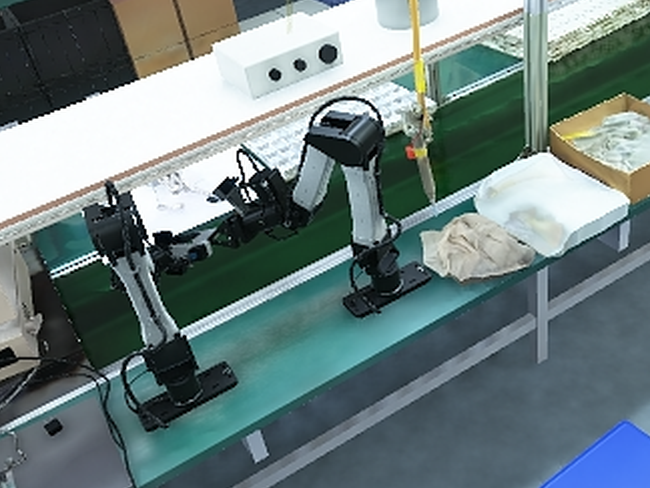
> Which of the point at <394, 93> and the white folded cloth @ <528, 207> is at the greater distance from the camera?
The point at <394, 93>
> The beige cloth rag @ <458, 244> — depth in m?
1.65 m
> What depth would a depth sensor at the camera report for the hanging dispenser @ <408, 117> in m?
1.61 m
> What's the range from the camera to the point at <157, 201> in m?
2.11 m
> What's the distance to the point at <456, 278> from the camera position in m?
1.60 m
